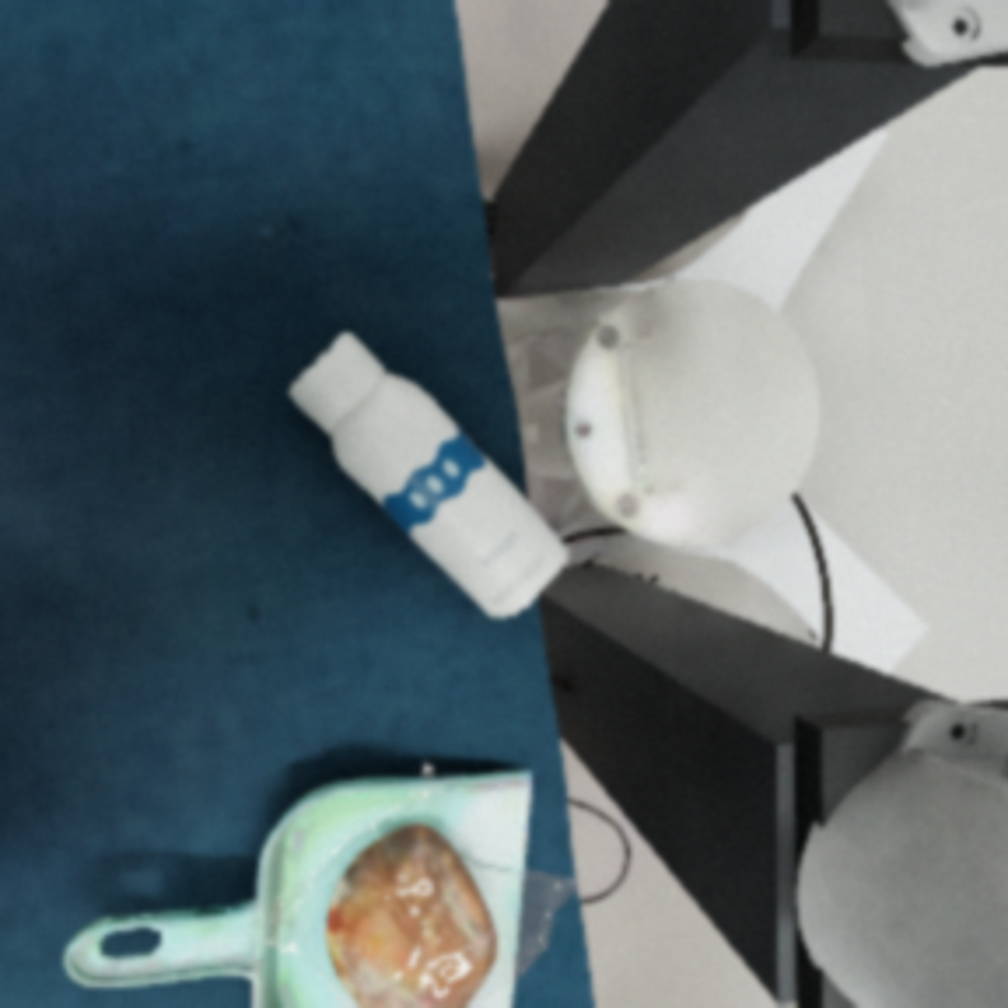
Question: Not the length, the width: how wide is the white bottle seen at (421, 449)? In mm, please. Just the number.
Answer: 48

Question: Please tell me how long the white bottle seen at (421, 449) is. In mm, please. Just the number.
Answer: 112

